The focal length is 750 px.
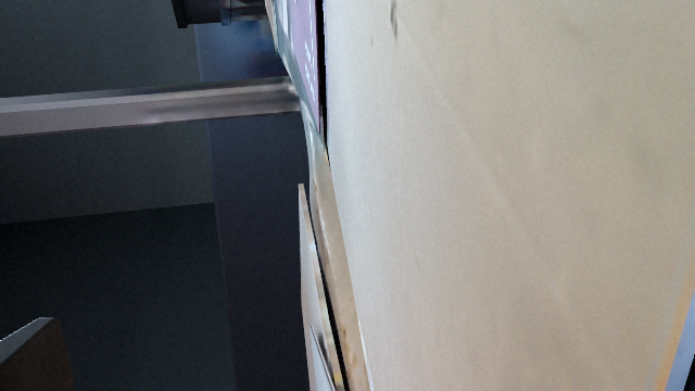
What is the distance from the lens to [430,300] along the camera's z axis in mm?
233

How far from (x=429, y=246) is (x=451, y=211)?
3.2 centimetres

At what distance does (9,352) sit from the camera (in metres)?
0.097

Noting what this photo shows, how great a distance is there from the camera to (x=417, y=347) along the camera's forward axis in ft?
0.855

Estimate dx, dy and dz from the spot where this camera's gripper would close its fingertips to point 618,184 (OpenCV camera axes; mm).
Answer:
(38, -25, -10)

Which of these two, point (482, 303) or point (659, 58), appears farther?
point (482, 303)

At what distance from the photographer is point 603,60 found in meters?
0.108

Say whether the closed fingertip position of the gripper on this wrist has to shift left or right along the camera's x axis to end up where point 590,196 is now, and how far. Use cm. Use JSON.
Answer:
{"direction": "right", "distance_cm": 3.7}

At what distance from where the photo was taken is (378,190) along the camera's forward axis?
331 millimetres

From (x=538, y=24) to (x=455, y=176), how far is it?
6.6 cm

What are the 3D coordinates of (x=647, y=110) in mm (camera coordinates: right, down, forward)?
(39, -11, 97)

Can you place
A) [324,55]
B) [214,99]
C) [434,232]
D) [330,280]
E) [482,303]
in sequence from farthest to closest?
[214,99]
[324,55]
[330,280]
[434,232]
[482,303]

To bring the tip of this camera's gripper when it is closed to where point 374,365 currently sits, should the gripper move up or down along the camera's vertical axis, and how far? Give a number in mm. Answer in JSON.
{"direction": "down", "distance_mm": 67}

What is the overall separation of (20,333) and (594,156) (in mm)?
87

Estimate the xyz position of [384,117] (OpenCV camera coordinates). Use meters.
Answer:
(0.015, -0.031, 0.296)

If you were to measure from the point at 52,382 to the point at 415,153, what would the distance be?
151 mm

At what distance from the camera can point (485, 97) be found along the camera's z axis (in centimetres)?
16.2

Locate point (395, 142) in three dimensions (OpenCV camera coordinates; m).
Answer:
(0.018, -0.019, 0.275)

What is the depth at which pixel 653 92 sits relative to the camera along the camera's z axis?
0.314ft

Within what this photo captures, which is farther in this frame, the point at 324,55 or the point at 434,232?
the point at 324,55

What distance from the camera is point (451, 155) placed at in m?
0.195

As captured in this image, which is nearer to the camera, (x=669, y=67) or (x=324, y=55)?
(x=669, y=67)

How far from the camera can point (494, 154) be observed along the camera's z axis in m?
0.159

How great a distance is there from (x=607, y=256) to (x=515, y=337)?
0.048 m

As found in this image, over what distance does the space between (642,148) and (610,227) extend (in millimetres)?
15

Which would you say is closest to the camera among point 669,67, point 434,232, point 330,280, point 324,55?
point 669,67

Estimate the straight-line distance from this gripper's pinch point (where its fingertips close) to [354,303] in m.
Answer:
0.390
